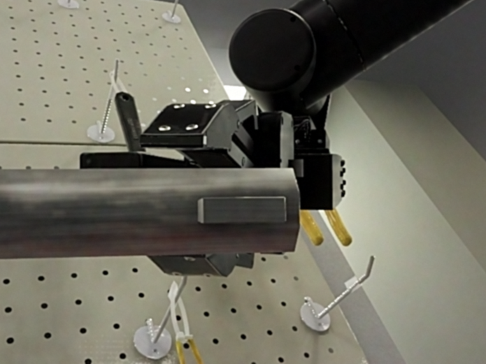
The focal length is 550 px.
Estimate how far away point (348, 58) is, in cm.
40.5
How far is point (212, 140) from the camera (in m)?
0.218
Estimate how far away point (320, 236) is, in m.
0.522
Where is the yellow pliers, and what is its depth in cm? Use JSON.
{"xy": [348, 239], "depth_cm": 54.1}
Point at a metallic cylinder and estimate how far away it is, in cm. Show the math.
Location: (97, 221)
Endpoints: (136, 168), (137, 255)
Apparent size = √((137 − 136)² + (255 − 168)²) = 87 px
Physical size ≈ 2.4 cm
Distance from the camera = focal length × physical size ÷ apparent size = 550 × 2.4 ÷ 87 = 15.2 cm
